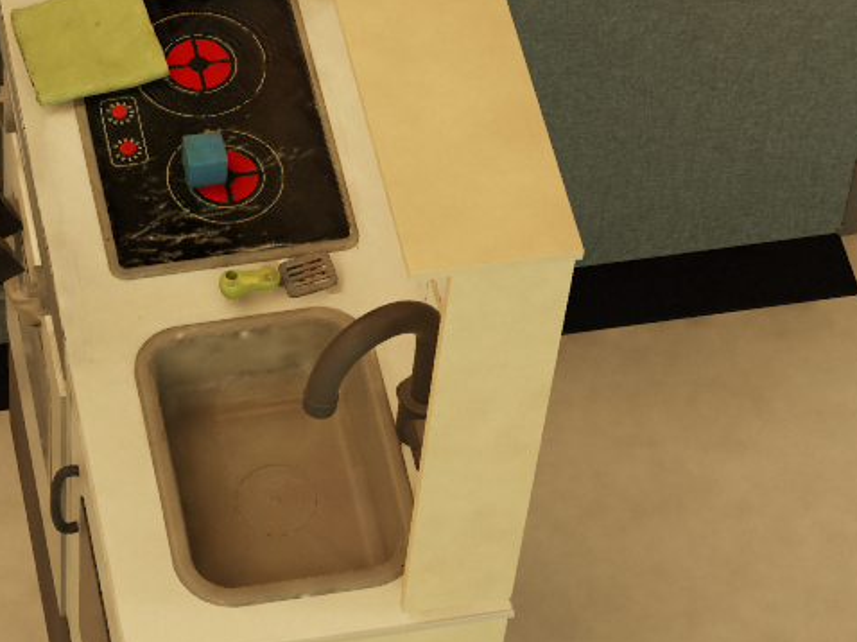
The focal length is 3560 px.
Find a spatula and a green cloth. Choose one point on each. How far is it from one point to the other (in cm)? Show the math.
Spatula: at (239, 282), depth ≈ 268.5 cm
Green cloth: at (51, 43), depth ≈ 283.7 cm
Difference across the image ≈ 23.5 cm
Depth difference = 283.7 - 268.5 = 15.2 cm
Straight-line distance = sqrt(difference across the image^2 + depth difference^2) = sqrt(23.5^2 + 15.2^2) = 28.0 cm
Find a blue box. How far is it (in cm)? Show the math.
Location: (212, 155)
Edge pixels: (201, 134), (208, 186)
Span in the image = sqrt((208 - 201)^2 + (186 - 134)^2) = 52 px
Physical span ≈ 4.0 cm
Distance = focal length * physical span / span in the image = 3560 * 4.0 / 52 = 273.8 cm
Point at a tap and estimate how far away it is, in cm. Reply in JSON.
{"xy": [409, 433], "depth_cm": 259.0}
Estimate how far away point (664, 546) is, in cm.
337.4
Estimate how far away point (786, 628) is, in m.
3.32
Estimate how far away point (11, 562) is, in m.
3.34
